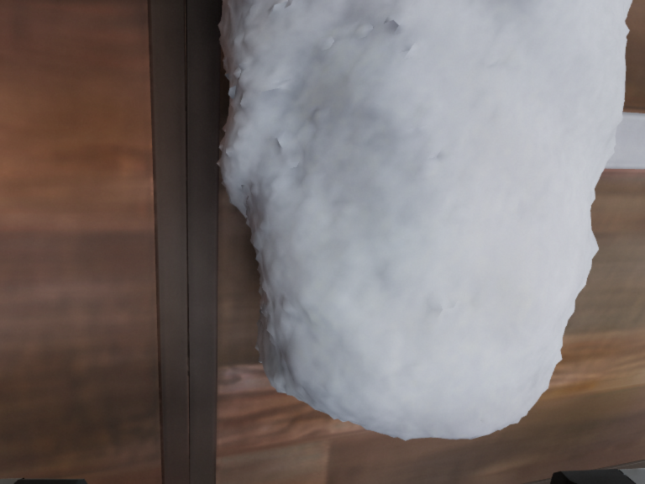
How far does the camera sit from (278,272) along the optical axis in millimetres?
124

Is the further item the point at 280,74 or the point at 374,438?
the point at 374,438

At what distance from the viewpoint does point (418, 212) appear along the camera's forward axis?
0.106m

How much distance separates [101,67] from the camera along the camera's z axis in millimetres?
162

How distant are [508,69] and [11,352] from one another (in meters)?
0.180

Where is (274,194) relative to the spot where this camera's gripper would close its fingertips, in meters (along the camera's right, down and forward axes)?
(-0.011, -0.057, 0.034)

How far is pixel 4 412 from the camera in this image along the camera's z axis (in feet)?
0.604

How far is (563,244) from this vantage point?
11.6 cm

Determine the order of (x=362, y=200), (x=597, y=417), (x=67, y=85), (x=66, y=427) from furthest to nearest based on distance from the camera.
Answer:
(x=597, y=417) → (x=66, y=427) → (x=67, y=85) → (x=362, y=200)

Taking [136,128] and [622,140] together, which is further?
[622,140]

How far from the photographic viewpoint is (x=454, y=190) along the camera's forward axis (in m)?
0.106

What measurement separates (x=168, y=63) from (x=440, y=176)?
0.107m

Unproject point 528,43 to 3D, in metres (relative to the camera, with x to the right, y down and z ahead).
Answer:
(0.042, -0.040, 0.105)

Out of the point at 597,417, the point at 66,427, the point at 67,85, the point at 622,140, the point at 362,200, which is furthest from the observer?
the point at 597,417

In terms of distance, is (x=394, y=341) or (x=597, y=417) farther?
(x=597, y=417)

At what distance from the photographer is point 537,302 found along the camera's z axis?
0.115 metres

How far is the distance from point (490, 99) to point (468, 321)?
0.047m

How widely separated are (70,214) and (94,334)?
45 millimetres

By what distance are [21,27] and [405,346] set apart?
0.144 meters

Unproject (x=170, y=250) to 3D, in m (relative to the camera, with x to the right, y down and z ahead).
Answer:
(-0.055, 0.003, 0.185)

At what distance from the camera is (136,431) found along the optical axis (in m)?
0.203

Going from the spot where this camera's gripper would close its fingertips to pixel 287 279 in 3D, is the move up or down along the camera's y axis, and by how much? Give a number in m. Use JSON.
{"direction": "up", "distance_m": 0.037}

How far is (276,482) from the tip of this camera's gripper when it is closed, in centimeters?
16.0

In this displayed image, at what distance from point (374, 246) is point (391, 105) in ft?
0.095

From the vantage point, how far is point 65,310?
0.181m

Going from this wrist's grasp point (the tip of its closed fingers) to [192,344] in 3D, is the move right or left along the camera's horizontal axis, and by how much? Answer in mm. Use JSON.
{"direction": "left", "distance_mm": 50}

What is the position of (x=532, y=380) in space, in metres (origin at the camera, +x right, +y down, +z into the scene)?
(0.054, 0.036, 0.133)
